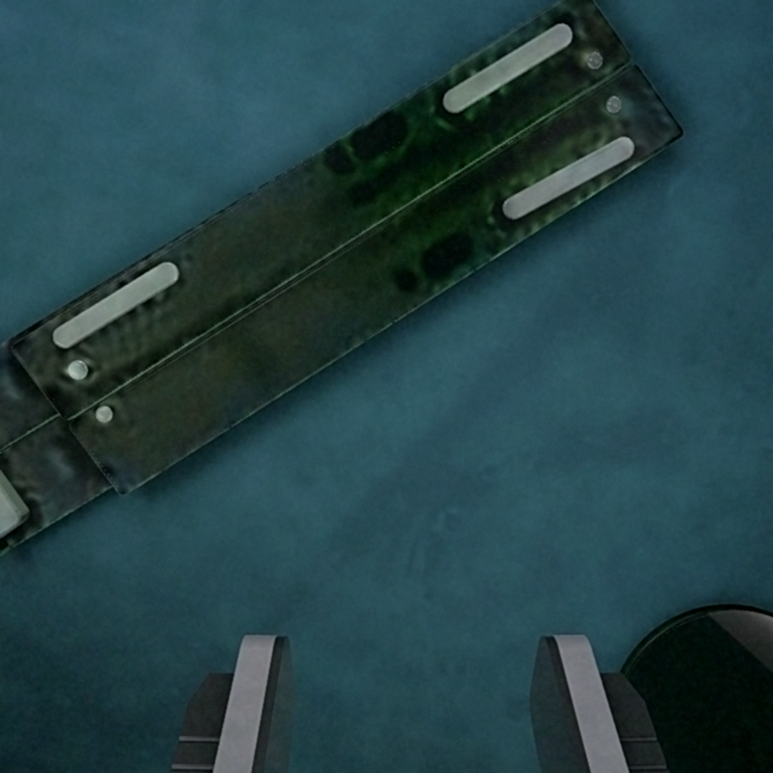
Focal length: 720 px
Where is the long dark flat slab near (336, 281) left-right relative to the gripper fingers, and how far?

Probably 2.1cm to the left.

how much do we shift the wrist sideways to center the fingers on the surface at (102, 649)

It comes to 10.8cm to the left.

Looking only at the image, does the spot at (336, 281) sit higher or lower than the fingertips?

In the image, the spot at (336, 281) appears higher than the fingertips.

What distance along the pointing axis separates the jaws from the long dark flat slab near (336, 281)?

14.4cm along the approach axis.

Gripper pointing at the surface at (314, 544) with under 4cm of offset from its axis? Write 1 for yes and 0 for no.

0

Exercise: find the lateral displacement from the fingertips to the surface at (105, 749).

Estimate: 10.8cm to the left.

